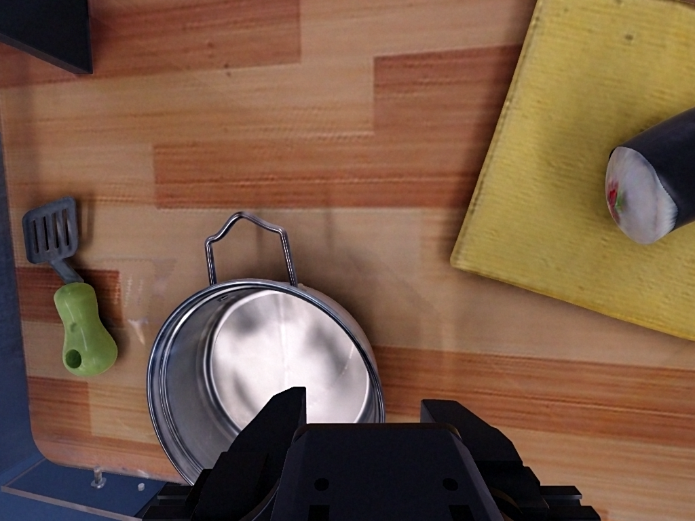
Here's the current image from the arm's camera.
What distance separates the spot at pixel (533,454) from the spot at pixel (623,425), in mm? Don't use digits. Thirty-six millimetres
In this picture, how far from the camera is the spot at pixel (158,519), in mm? Don't use digits. Eighty-one millimetres
Between the spot at pixel (662,249) and the spot at pixel (533,454), which is at greater depth? The spot at pixel (533,454)
Tell me how far into the scene the spot at pixel (379,11) sits, measured from the camera. Report lengths in mm. Don't use digits. One hundred forty-eight millimetres
Is the spot at pixel (304,274) farther from the camera than the spot at pixel (246,285)? Yes
